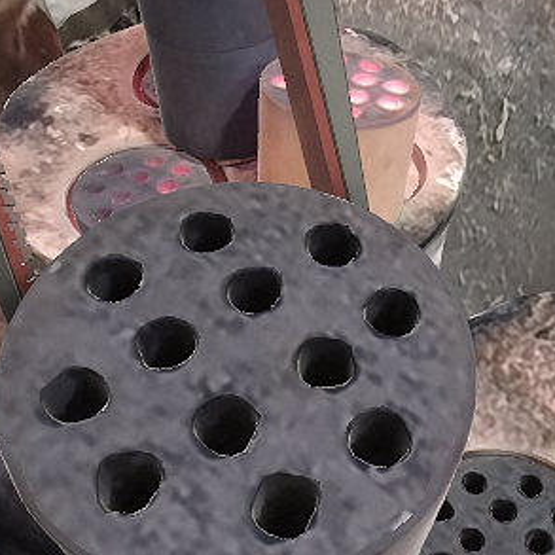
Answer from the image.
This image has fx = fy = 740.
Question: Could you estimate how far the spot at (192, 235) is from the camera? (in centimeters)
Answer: 18.4 cm

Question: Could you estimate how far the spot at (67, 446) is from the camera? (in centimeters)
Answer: 14.4 cm

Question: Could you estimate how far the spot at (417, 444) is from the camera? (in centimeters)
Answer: 14.1 cm

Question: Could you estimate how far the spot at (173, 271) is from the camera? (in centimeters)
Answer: 16.9 cm

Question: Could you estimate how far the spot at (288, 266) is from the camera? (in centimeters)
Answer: 16.9 cm

